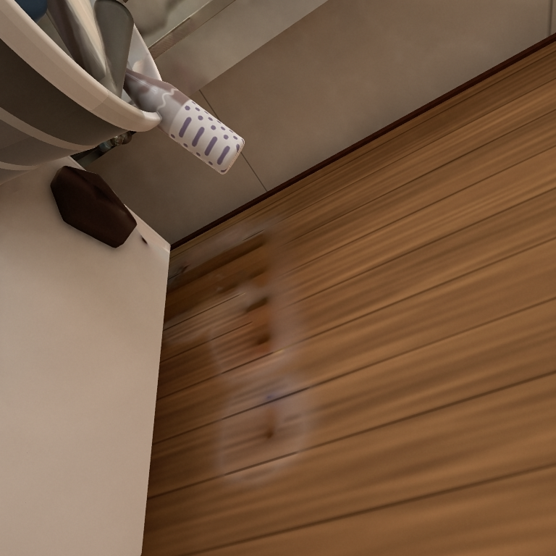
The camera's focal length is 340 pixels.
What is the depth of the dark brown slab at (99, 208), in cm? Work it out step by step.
Real size ≈ 15.1 cm
Endpoints: (52, 181), (133, 228)
Apparent size = √((133 − 52)² + (228 − 181)²) = 94 px
Distance from the camera = focal length × real size ÷ apparent size = 340 × 15.1 ÷ 94 = 54.6 cm
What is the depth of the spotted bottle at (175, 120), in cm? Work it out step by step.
Real size ≈ 5.1 cm
Endpoints: (165, 134), (191, 100)
Apparent size = √((191 − 165)² + (134 − 100)²) = 43 px
Distance from the camera = focal length × real size ÷ apparent size = 340 × 5.1 ÷ 43 = 40.3 cm
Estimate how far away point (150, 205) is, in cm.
105.7
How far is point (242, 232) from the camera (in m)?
1.029
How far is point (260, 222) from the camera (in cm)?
101.0
